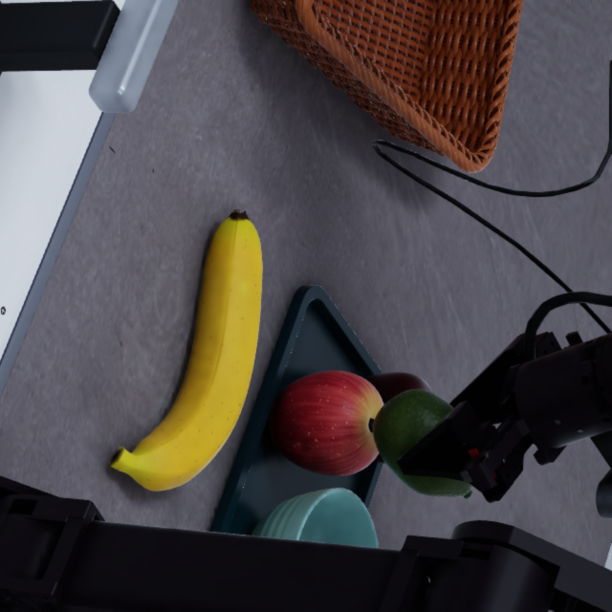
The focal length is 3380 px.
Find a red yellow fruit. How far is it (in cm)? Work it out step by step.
Pixel: (328, 420)
Edges: (320, 474), (330, 371)
Size in pixels = √((330 − 320)² + (474 − 371)²) = 103 px
Real size ≈ 6.8 cm
Depth = focal length × real size ÷ size in pixels = 3380 × 6.8 ÷ 103 = 223.1 cm
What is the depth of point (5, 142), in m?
1.99
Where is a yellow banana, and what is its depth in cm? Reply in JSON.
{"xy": [215, 337], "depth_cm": 214.1}
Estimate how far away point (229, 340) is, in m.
2.14
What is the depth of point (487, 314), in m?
2.51
